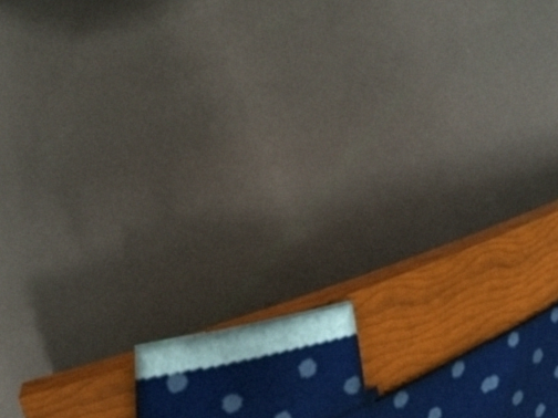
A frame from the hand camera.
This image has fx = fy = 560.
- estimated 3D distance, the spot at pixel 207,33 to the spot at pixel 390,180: 13.8 centimeters
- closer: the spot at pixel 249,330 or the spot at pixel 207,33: the spot at pixel 249,330
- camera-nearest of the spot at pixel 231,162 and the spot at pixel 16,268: the spot at pixel 16,268
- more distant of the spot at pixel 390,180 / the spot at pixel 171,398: the spot at pixel 390,180
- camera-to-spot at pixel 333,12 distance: 32.0 centimeters
